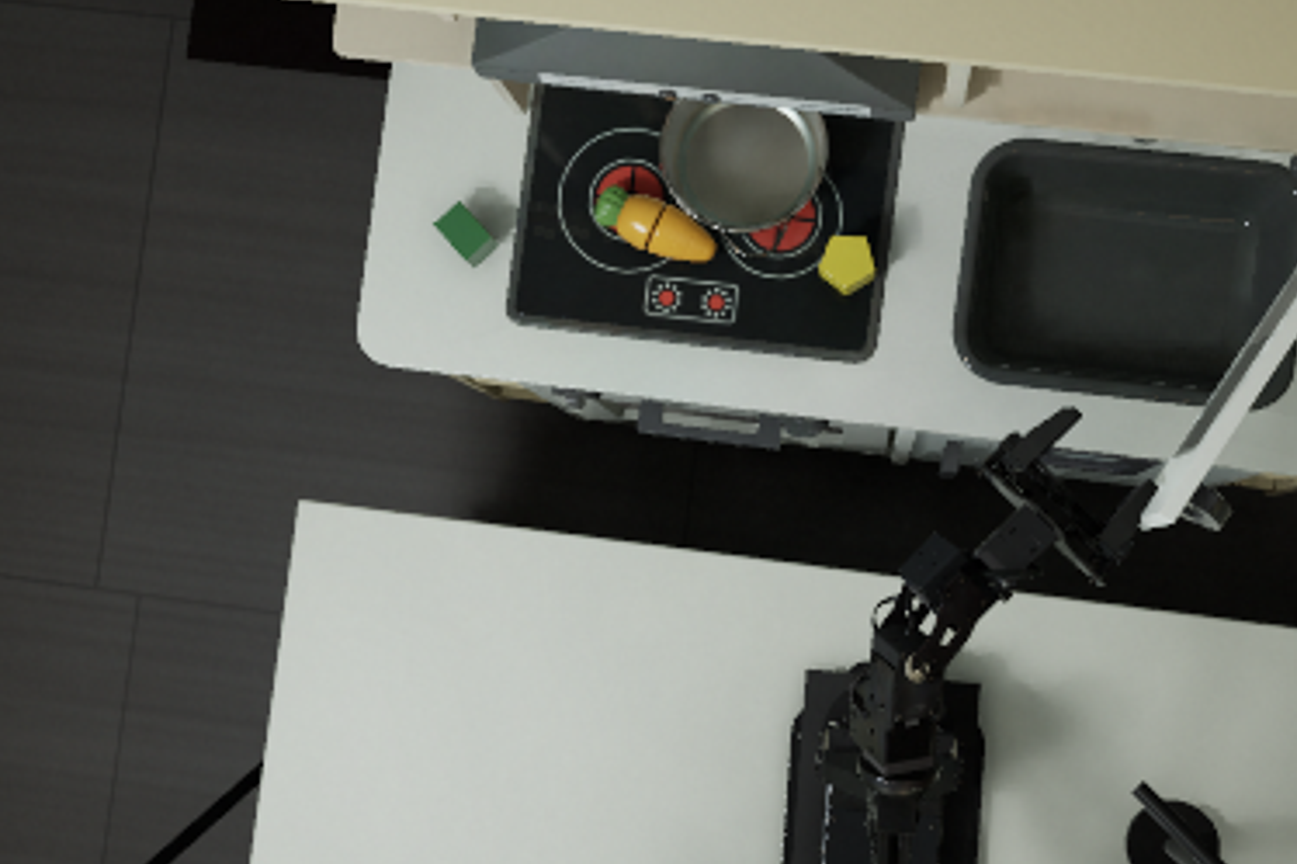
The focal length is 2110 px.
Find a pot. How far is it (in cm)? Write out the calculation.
Pixel: (705, 175)
Endpoints: (663, 172), (814, 188)
Apparent span = √((814 - 663)² + (188 - 172)²) = 152 px
Physical span ≈ 11.4 cm
Distance = focal length × physical span / apparent span = 2110 × 11.4 / 152 = 158.2 cm
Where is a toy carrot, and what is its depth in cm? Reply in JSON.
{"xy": [691, 241], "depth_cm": 153.6}
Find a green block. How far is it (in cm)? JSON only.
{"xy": [466, 237], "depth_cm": 155.1}
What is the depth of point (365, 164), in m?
2.17
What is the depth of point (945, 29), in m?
1.15
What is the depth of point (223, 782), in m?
2.16
